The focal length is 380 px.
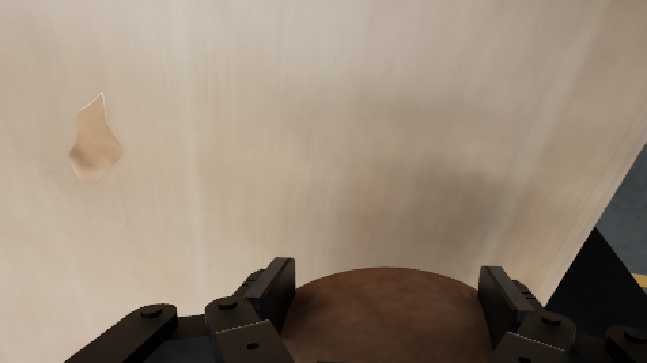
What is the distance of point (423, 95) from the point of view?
19.2cm

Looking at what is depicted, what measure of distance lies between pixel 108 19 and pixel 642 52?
25.4 cm

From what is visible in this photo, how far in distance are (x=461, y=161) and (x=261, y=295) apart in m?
0.140

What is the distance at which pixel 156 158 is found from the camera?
0.776 ft

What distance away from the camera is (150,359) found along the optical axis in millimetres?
101

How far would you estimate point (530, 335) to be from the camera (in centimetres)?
8.8

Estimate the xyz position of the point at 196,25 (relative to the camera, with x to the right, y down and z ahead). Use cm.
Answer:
(-5.9, -7.4, 19.4)

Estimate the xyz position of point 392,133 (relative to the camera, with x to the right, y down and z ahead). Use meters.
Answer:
(0.038, -0.026, 0.205)

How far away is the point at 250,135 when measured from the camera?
8.63 inches

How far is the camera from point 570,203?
0.687 ft

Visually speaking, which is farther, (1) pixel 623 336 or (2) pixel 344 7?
(2) pixel 344 7

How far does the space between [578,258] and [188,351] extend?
634 mm

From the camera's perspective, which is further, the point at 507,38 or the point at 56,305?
the point at 56,305

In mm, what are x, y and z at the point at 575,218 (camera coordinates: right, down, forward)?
(153, 22, 214)

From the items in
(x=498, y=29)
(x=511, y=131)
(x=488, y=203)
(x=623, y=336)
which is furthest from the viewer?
(x=488, y=203)

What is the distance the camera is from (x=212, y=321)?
3.93 inches

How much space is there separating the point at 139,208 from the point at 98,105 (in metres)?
0.068

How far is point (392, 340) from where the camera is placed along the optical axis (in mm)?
118

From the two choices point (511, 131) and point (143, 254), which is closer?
point (511, 131)

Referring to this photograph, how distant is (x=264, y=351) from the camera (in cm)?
7.8

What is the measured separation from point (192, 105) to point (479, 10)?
15.2 cm

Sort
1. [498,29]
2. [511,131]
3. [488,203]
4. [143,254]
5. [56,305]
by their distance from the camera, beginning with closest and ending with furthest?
[498,29] < [511,131] < [488,203] < [143,254] < [56,305]

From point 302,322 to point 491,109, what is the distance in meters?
0.140
